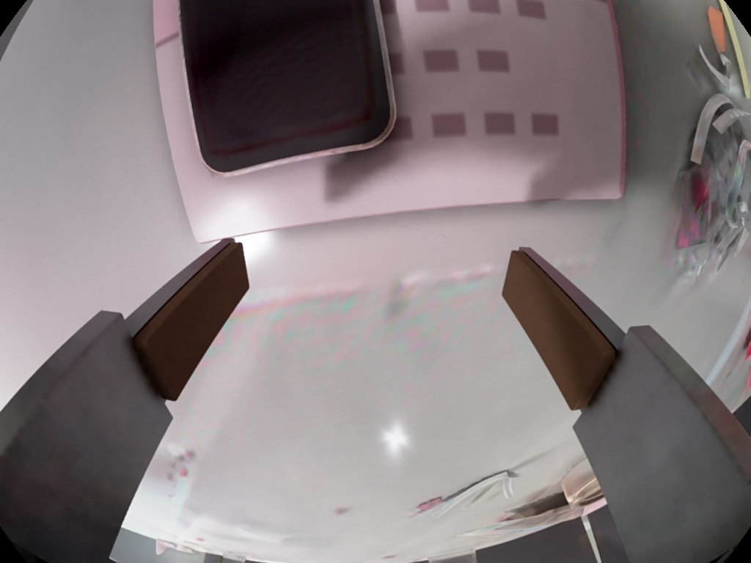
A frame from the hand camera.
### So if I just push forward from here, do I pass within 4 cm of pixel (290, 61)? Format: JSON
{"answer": false}

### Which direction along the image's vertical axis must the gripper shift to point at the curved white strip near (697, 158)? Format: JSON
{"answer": "up"}

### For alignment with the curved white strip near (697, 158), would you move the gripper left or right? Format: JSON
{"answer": "right"}

